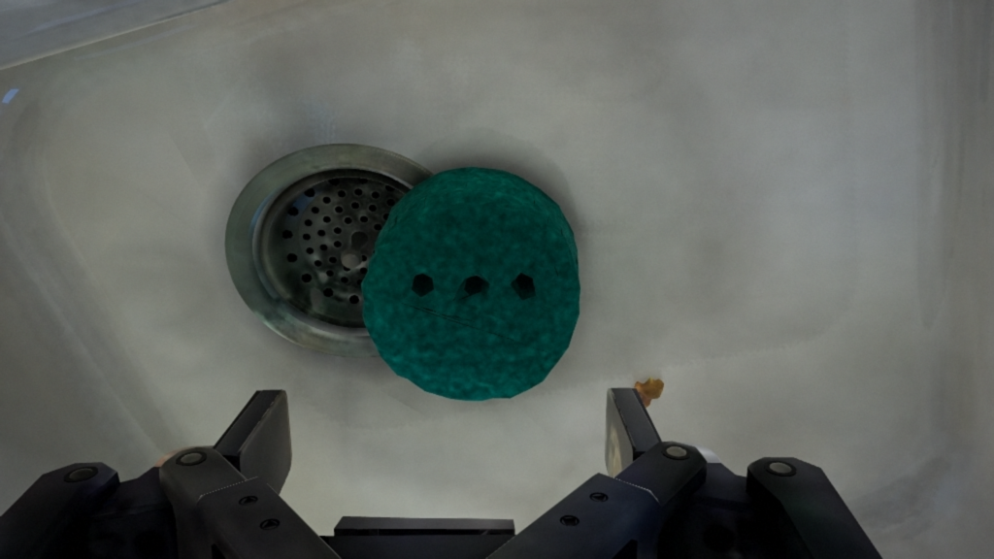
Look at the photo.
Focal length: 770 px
Q1. Checking alignment with the green scrubber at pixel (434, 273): does the arm go left or right?
A1. left

Q2. How far is the spot at pixel (352, 236) in front of your fingers, counting only the gripper's forward direction? Give it in mm. Number only.
A2. 170

Q3. Within 29 mm, is the end effector aimed at the spot at pixel (324, 260)? True or false?
A3. False

Q4. Looking at the image, is the spot at pixel (352, 236) situated on the gripper's left or right?
A4. left

Q5. Which way, up or down in its own camera frame, should the end effector shift to point directly at the green scrubber?
A5. up

Q6. Find the gripper displacement, left-right and up-down in the camera view, that aligns it with the spot at pixel (470, 195). Give it in mm.
A6. right 2 and up 43

Q7. vertical offset, wrist-cam image, gripper line to the spot at pixel (352, 236)
Give it in mm.
A7. up 14

